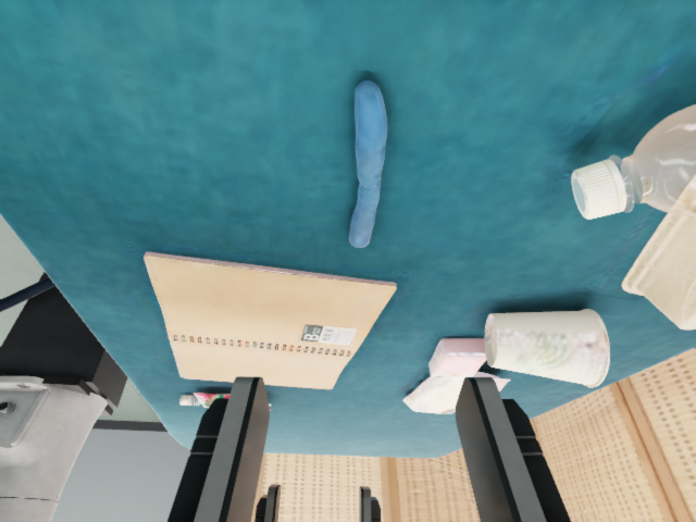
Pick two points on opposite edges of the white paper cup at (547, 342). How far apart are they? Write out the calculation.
Real span: about 6.1 cm
Endpoints: (547, 312), (547, 377)
Span in pixels = 377 - 312 = 65 px
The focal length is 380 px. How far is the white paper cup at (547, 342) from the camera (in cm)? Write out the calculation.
Distance = focal length * real span / span in pixels = 380 * 6.1 / 65 = 35.7 cm
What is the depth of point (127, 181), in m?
0.244
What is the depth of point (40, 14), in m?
0.167
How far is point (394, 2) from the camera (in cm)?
16.3
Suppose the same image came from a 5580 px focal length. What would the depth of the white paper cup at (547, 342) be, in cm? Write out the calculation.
Distance = focal length * real span / span in pixels = 5580 * 6.1 / 65 = 523.7 cm
